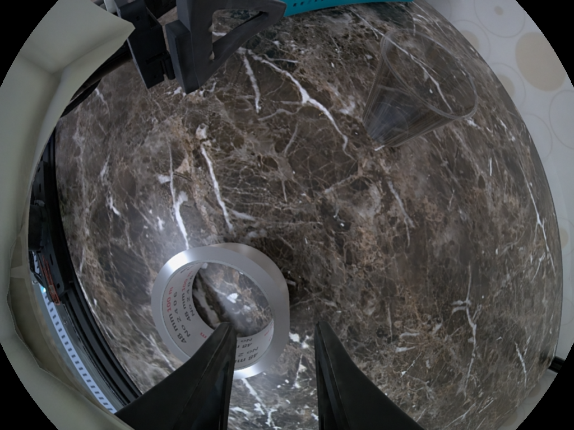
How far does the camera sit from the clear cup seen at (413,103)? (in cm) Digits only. 10.0
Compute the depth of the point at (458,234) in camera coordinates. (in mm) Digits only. 172
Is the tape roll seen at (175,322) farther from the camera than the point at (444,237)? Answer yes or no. no
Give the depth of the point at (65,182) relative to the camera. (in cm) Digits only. 17.9
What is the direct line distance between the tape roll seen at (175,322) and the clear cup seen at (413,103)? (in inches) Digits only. 8.4
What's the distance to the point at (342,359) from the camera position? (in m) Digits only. 0.062
